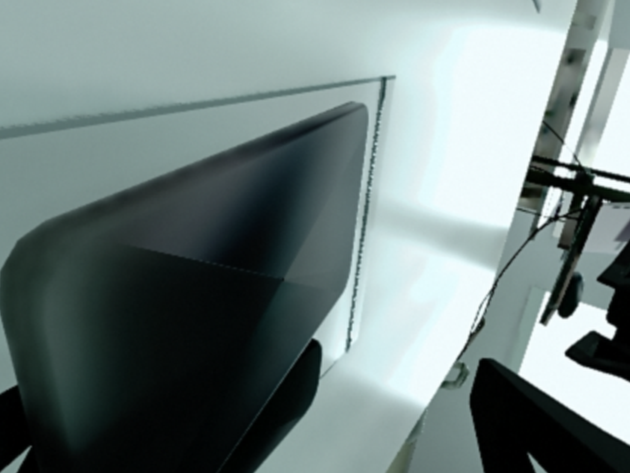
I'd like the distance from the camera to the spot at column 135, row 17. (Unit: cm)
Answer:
10.8 cm
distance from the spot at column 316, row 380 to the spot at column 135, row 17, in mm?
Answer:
188 mm
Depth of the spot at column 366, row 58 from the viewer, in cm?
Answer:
21.6 cm
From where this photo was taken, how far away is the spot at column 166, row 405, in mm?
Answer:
106 mm
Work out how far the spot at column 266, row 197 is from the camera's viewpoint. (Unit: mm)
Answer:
129 mm
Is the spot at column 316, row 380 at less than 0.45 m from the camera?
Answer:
Yes
